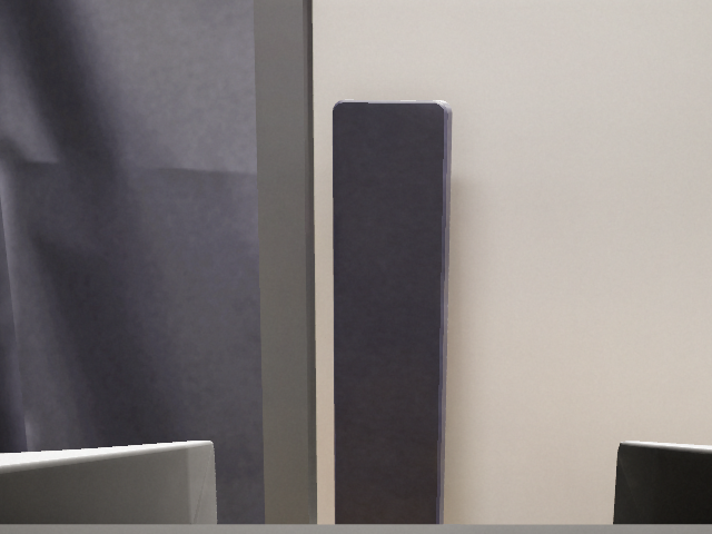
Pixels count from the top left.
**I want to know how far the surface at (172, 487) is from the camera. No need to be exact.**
0.10 m

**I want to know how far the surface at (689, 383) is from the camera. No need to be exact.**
0.23 m

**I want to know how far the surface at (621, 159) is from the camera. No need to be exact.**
0.23 m

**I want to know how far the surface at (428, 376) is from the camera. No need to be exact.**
0.22 m

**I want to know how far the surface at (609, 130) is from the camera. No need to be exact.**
0.23 m

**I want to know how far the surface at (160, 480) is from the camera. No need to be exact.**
0.09 m

